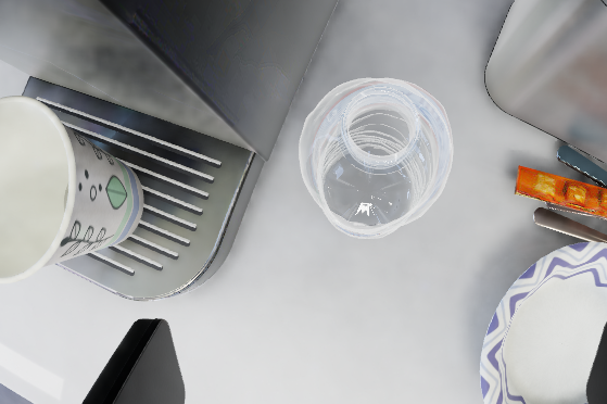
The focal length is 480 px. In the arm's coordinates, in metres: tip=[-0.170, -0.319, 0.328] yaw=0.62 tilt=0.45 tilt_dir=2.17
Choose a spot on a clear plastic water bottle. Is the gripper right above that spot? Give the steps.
Clear plastic water bottle: at (365, 166)
Going straight down, the gripper lands at: (366, 274)
Error right in the picture ≈ -0.004 m
Error up in the picture ≈ 0.044 m
Picture right, in the arm's axes = (cos(yaw), sin(yaw)) = (cos(0.62), sin(0.62)) = (0.814, 0.581)
Picture up, in the arm's axes = (-sin(yaw), cos(yaw)) = (-0.581, 0.814)
Move = error right × picture right + error up × picture up = -0.004 × (0.814, 0.581) + 0.044 × (-0.581, 0.814) = (-0.029, 0.033) m
New position = tip + move = (-0.170, -0.319) + (-0.029, 0.033) = (-0.199, -0.286) m
Distance to move = √((-0.029)² + 0.033²) = 0.044 m
Lined up (within 0.02 m)? 0.044 ≥ 0.02, so no
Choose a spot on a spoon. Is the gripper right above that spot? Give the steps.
Spoon: at (596, 174)
Going straight down, the gripper lands at: (366, 274)
Error right in the picture ≈ 0.167 m
Error up in the picture ≈ 0.072 m
Picture right, in the arm's axes = (cos(yaw), sin(yaw)) = (cos(0.62), sin(0.62)) = (0.814, 0.581)
Picture up, in the arm's axes = (-sin(yaw), cos(yaw)) = (-0.581, 0.814)
Move = error right × picture right + error up × picture up = 0.167 × (0.814, 0.581) + 0.072 × (-0.581, 0.814) = (0.094, 0.156) m
New position = tip + move = (-0.170, -0.319) + (0.094, 0.156) = (-0.076, -0.163) m
Distance to move = √(0.094² + 0.156²) = 0.182 m
Lined up (within 0.02 m)? 0.182 ≥ 0.02, so no
